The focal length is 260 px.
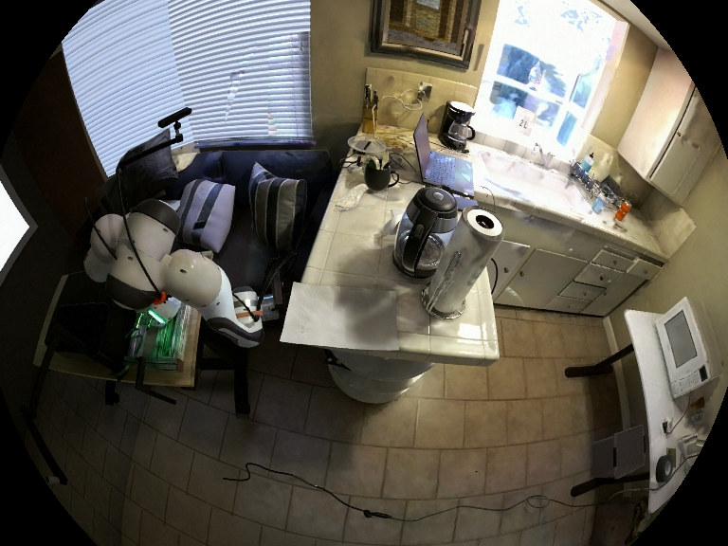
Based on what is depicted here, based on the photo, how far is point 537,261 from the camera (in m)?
1.339

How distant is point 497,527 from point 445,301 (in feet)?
5.030

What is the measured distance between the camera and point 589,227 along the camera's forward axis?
1.061 m

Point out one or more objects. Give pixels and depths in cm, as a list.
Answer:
- dish rack (591, 186): 114.7 cm
- black mug (379, 183): 92.9 cm
- black coffee maker (458, 114): 114.9 cm
- striped pillow (287, 200): 120.0 cm

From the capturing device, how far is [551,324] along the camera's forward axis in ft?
5.644

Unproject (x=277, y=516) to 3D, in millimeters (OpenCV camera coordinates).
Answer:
(-458, 1285, 909)

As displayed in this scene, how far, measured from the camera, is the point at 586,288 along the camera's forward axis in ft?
4.756

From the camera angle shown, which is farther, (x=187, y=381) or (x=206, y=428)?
(x=206, y=428)

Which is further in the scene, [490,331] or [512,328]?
[512,328]

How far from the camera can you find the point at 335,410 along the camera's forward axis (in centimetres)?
132.1

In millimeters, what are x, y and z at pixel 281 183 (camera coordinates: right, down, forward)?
(-403, -435, 1183)

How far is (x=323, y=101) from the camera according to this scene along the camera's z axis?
1.362 m

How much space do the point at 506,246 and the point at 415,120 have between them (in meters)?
0.914

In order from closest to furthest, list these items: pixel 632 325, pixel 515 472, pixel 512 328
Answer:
pixel 632 325, pixel 515 472, pixel 512 328

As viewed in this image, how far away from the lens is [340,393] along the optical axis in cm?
138.5

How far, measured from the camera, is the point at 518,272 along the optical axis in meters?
1.450

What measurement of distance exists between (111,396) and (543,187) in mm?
3214

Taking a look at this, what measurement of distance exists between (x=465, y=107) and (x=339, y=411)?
182.7cm
